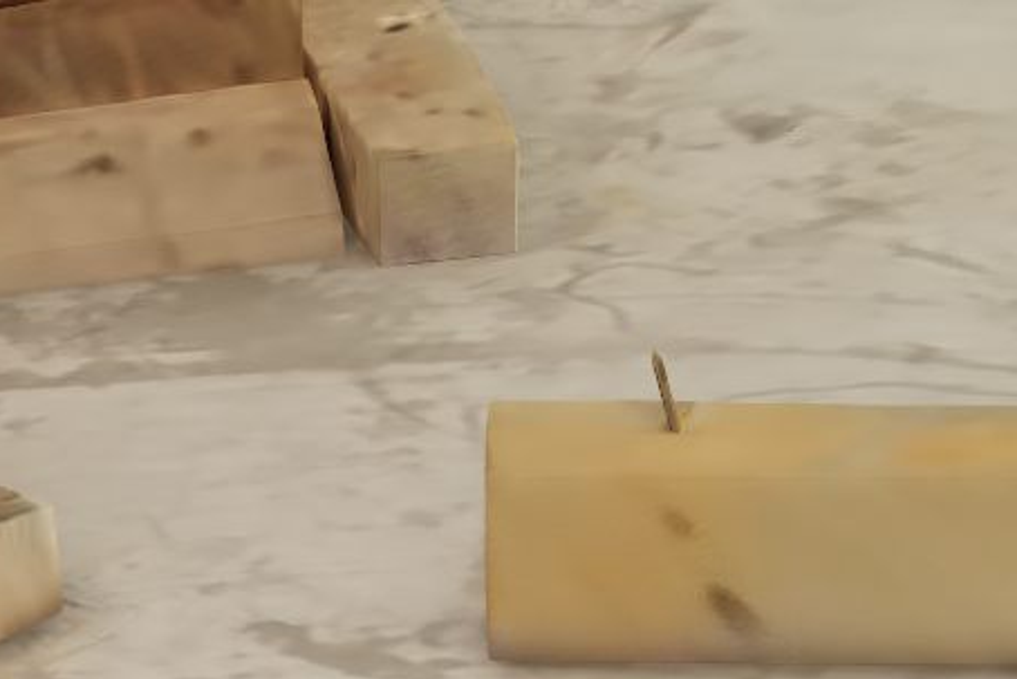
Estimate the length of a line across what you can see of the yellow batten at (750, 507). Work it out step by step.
True size ~ 6.6 cm
Edge pixels: (748, 662), (753, 401)
Size in the image = sqrt((753 - 748)**2 + (662 - 401)**2) = 261 px
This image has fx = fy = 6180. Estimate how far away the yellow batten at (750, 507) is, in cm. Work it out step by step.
Depth = focal length * true size / size in the image = 6180 * 6.6 / 261 = 156.3 cm
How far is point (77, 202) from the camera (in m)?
1.84
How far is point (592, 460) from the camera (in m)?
1.55
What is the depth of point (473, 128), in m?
1.83
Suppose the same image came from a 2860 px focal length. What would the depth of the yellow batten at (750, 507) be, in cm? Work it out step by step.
Depth = focal length * true size / size in the image = 2860 * 6.6 / 261 = 72.3 cm
